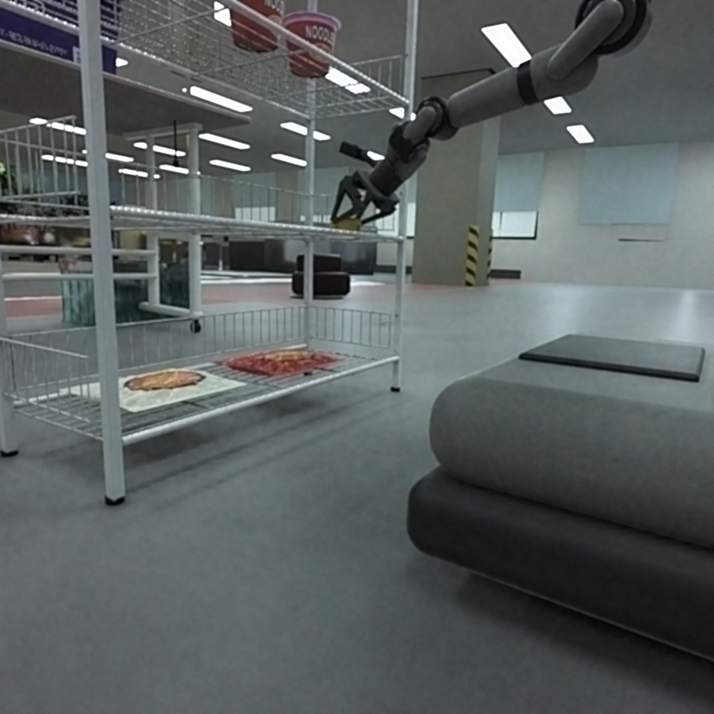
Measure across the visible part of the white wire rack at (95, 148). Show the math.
Physical size ≈ 55.3 cm
Edges: (208, 6), (208, 419)
Apparent size = 419 − 6 = 413 px
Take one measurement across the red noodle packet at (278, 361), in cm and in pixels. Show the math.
Physical size ≈ 22.2 cm
Edges: (228, 366), (338, 357)
Apparent size = √((338 − 228)² + (366 − 357)²) = 110 px
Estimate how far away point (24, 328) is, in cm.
193.2
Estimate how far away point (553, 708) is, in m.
0.347
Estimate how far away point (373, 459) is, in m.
0.773
